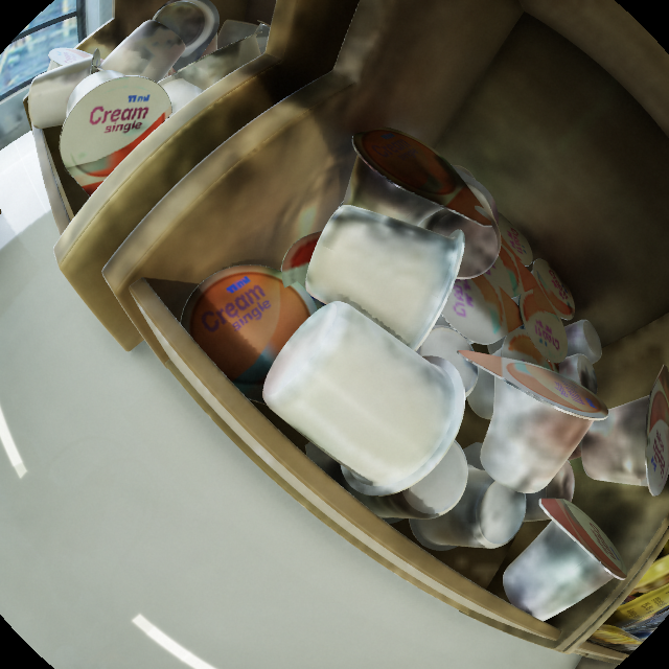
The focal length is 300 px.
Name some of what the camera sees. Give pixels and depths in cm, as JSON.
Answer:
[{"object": "sealed creamer", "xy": [546, 579], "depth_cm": 4.4}]

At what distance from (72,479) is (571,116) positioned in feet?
0.773

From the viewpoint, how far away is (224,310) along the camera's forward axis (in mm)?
68

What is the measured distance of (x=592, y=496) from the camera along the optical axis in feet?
0.240

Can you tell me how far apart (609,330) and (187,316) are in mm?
195

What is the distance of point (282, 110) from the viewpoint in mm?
50

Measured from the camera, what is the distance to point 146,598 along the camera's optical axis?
5.7cm

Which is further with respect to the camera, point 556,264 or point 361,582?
point 556,264

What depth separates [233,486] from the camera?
0.084m

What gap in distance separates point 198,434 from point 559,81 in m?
0.196

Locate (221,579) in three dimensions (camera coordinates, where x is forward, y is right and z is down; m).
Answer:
(0.069, -0.036, 0.079)

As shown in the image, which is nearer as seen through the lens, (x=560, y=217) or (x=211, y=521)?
(x=211, y=521)

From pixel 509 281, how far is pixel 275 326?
9.4cm

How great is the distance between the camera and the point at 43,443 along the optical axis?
6.6 centimetres

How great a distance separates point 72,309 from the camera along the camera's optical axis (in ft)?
0.288

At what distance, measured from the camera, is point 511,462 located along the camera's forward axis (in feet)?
0.198

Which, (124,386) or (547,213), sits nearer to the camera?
(124,386)

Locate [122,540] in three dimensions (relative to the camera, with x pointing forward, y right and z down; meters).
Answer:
(0.064, -0.069, 0.067)
